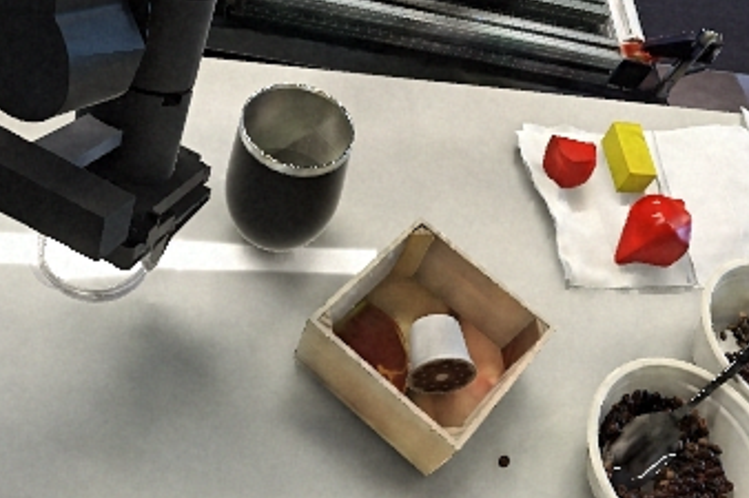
Measure the black tumbler located at (295, 136) for me, longest side. A rough figure will do. -> 12cm
How wide should I open the fingers to get around the black tumbler located at (295, 136)? A rough figure will do. -> 8cm
What's the depth of the black tumbler located at (295, 136) in this frame? A rough figure will do. -> 54cm
Report the depth value at the wooden box located at (486, 310). A rough figure will do. -> 54cm
